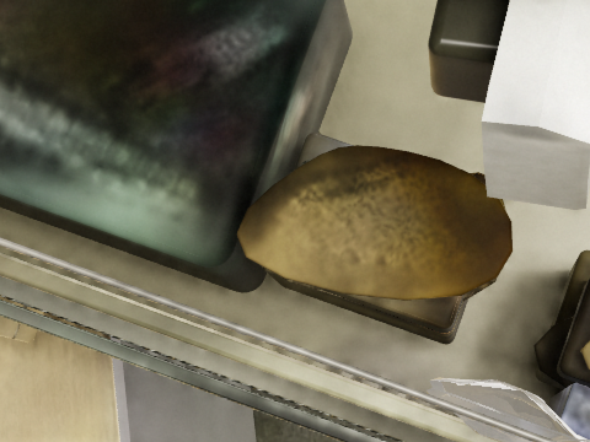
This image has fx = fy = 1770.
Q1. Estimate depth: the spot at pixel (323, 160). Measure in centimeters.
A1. 67.9 cm.

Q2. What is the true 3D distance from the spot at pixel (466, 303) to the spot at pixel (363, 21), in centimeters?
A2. 13.8 cm.

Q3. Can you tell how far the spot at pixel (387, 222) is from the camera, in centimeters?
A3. 67.2 cm.

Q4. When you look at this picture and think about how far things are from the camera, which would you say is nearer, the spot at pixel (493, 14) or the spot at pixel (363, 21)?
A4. The spot at pixel (493, 14).

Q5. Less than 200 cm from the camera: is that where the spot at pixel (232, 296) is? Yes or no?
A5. Yes.

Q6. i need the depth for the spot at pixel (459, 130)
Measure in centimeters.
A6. 79.5 cm.

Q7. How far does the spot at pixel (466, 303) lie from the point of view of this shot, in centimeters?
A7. 77.4 cm.

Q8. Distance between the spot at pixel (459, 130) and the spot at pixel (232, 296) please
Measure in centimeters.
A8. 12.6 cm.

